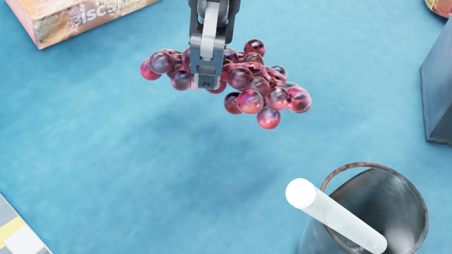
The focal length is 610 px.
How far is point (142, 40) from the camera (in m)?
0.679
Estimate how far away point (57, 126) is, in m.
0.602
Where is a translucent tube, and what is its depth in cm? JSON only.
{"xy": [340, 224], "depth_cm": 44.5}
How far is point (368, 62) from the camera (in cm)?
69.0
